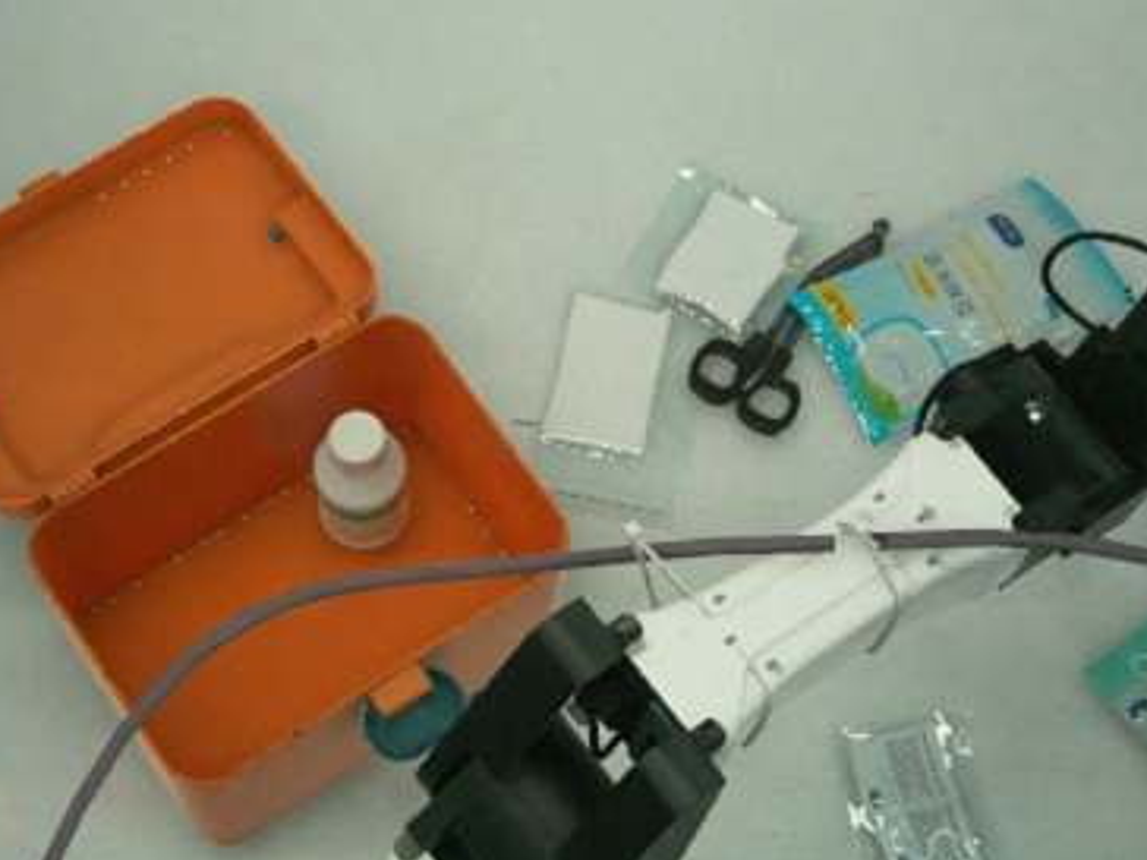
Query: What's the distance to the black handled scissors located at (745, 389) from the camera position (meters)?
Result: Around 1.52 m.
Query: What's the distance to the white gauze packet located at (748, 285) from the camera position (meters)?
Result: Around 1.54 m.
Query: What's the distance to the clear plastic packet located at (943, 845) from the camera position (meters)?
Result: Around 1.43 m.
Query: What's the distance to the white gauze located at (634, 470) from the camera position (meters)?
Result: Around 1.50 m.
Query: What's the distance to the white bottle located at (348, 502) from the camera position (meters)?
Result: Around 1.41 m.
Query: Jaw opening for the white gauze packet located at (748, 285) (meters)?
Result: Around 0.09 m.
Query: Distance, the black handled scissors located at (745, 389) to the white bottle located at (348, 502) (meters)?
Result: Around 0.23 m.
